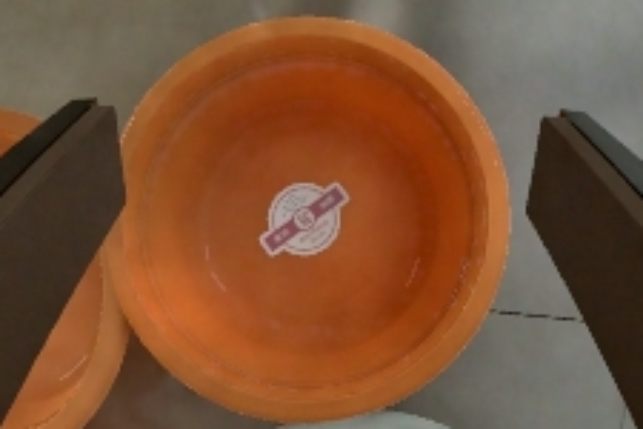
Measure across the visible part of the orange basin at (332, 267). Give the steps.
Real size ≈ 29.6 cm
Opposite edges: (281, 422), (339, 20)
Size in the image = √((339 - 281)² + (422 - 20)²) = 406 px
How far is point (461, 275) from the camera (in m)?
0.46
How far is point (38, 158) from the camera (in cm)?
6.3
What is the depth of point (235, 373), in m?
0.47
